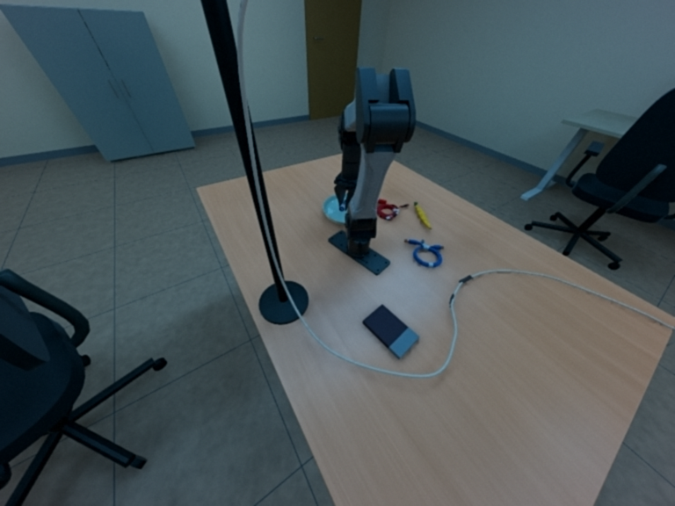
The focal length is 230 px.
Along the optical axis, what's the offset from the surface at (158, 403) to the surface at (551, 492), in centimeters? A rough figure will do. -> approx. -67 cm
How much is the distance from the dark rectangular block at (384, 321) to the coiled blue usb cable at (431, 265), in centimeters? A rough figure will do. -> approx. 24 cm
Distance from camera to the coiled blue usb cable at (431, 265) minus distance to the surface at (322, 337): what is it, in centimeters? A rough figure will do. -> approx. 15 cm
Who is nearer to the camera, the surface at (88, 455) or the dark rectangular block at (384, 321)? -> the dark rectangular block at (384, 321)
